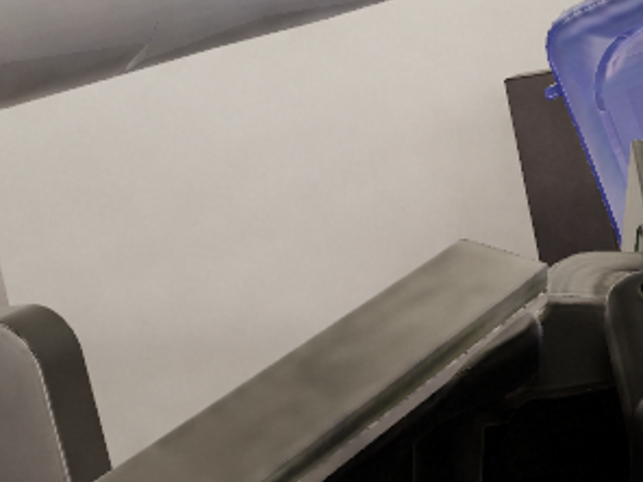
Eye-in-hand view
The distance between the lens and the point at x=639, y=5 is twenty-seven centimetres.
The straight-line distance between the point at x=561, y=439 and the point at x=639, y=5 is seventeen centimetres.
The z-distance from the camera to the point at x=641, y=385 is eleven centimetres.
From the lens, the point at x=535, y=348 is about twelve centimetres away.
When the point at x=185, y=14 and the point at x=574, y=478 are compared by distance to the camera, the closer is the point at x=574, y=478.
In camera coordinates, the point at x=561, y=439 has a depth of thirteen centimetres.
